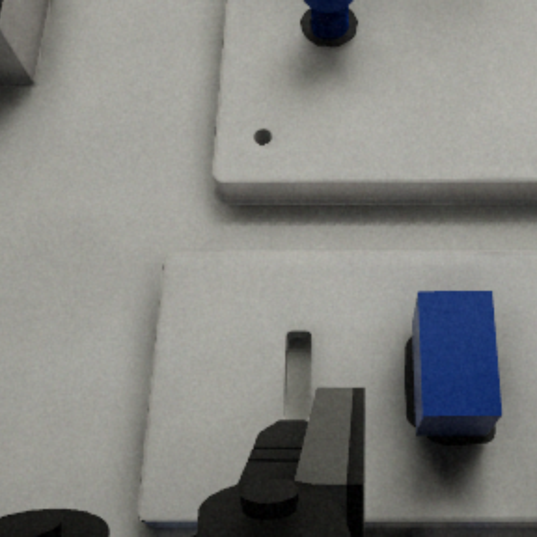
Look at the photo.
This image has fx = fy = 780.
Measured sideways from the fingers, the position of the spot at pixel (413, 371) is 5 mm left.
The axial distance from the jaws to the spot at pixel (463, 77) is 69 mm.
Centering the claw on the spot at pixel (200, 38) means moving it 51 mm left and 71 mm up.
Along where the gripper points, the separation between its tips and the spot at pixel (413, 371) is 36 mm.
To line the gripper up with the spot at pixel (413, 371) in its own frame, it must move 4 mm up.
